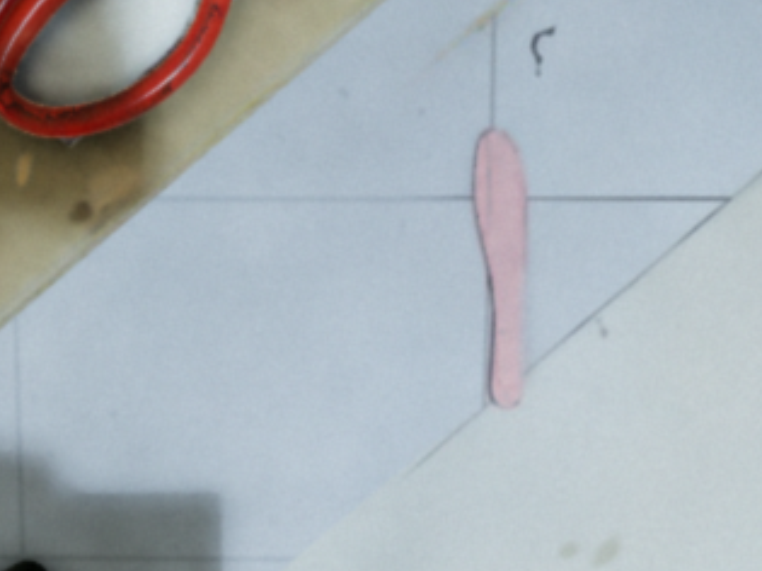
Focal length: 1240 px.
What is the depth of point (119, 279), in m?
1.052
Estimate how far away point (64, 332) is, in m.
1.059
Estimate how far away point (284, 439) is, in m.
1.068
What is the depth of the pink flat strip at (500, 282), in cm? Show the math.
True span ≈ 21.0 cm
Endpoints: (492, 133), (507, 384)
Span in the image = sqrt((507 - 492)^2 + (384 - 133)^2) = 251 px
Distance from the camera = focal length * true span / span in the image = 1240 * 21.0 / 251 = 103.7 cm
